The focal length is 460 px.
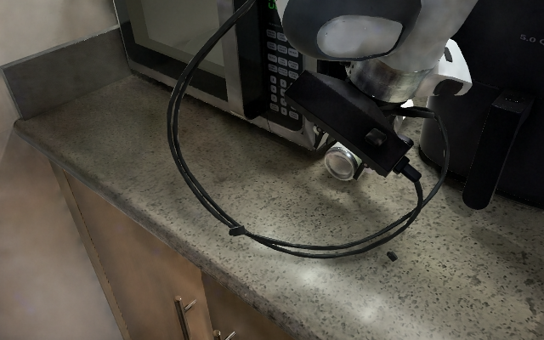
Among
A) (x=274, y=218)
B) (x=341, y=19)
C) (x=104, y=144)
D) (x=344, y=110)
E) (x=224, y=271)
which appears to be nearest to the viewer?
(x=341, y=19)

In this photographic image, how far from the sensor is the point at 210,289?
0.679 meters

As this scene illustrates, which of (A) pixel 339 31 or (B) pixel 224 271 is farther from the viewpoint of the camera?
(B) pixel 224 271

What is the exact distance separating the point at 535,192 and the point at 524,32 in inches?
7.97

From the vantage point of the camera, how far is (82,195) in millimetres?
883

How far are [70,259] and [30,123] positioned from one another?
1.211 feet

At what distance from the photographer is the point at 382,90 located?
463 millimetres

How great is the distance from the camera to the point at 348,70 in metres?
0.484

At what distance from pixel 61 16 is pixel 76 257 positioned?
21.20 inches

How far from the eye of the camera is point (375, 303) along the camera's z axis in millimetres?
494

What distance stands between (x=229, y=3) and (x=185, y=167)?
0.777 ft

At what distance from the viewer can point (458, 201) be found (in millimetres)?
615

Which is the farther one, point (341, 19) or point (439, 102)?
point (439, 102)

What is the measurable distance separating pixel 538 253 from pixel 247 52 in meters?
0.454

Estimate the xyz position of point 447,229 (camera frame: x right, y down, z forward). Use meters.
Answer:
(0.219, 0.074, 0.577)

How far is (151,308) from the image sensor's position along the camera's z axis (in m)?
0.948

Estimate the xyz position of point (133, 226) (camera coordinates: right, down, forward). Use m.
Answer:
(-0.231, 0.095, 0.774)

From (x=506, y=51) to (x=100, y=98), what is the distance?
0.700m

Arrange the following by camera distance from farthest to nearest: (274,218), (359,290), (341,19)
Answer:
(274,218) → (359,290) → (341,19)

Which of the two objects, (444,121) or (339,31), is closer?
(339,31)

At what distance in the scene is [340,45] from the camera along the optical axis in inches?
14.92

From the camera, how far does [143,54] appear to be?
2.835 ft

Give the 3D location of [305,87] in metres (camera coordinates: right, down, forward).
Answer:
(0.034, -0.083, 0.468)
